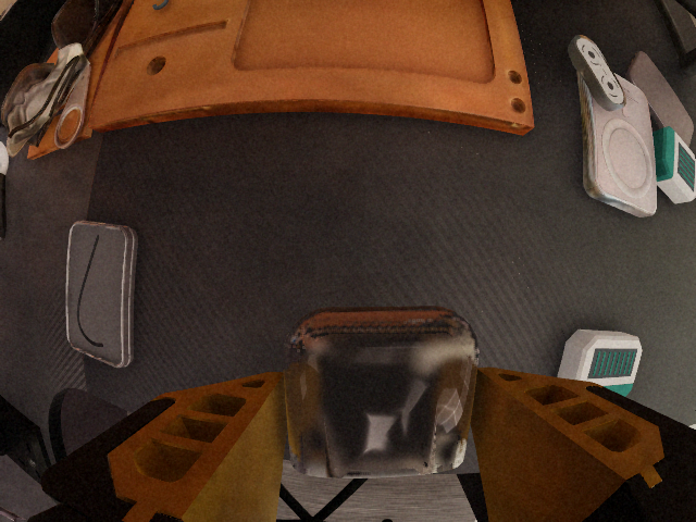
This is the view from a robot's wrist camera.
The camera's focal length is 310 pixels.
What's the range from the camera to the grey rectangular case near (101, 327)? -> 15.2 centimetres
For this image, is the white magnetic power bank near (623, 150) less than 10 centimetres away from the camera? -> no
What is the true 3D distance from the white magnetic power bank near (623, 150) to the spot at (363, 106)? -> 16.7 centimetres
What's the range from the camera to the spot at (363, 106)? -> 14.5 centimetres
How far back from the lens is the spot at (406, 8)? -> 14.3 centimetres
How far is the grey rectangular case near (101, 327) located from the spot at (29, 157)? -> 16.8 centimetres
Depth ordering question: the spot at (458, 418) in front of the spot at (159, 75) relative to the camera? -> yes
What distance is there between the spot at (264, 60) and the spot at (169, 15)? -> 9.3 centimetres
